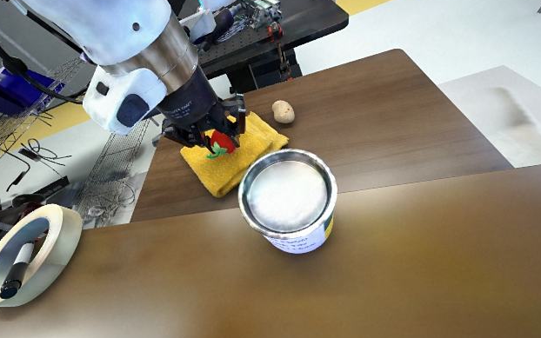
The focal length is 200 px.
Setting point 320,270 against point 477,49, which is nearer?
point 320,270

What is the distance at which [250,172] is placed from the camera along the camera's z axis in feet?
0.485

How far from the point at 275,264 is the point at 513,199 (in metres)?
0.173

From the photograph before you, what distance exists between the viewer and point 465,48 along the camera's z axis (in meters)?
1.391

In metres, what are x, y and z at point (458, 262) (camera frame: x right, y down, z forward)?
(0.120, 0.061, 0.140)

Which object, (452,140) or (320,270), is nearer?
(320,270)

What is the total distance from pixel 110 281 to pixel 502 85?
5.893 feet

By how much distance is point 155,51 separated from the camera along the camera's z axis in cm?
15.8

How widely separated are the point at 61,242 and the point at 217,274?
0.647ft

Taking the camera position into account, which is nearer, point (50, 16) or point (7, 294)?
point (50, 16)

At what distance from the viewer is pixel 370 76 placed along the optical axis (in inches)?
17.49

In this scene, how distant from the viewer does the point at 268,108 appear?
18.59 inches

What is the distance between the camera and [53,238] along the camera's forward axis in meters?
0.200

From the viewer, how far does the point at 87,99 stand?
0.180 metres

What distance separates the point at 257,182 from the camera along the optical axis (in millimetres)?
150

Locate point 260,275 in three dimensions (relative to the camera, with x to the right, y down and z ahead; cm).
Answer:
(-1.0, 8.7, 15.9)

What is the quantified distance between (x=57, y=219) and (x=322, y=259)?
30.7 centimetres
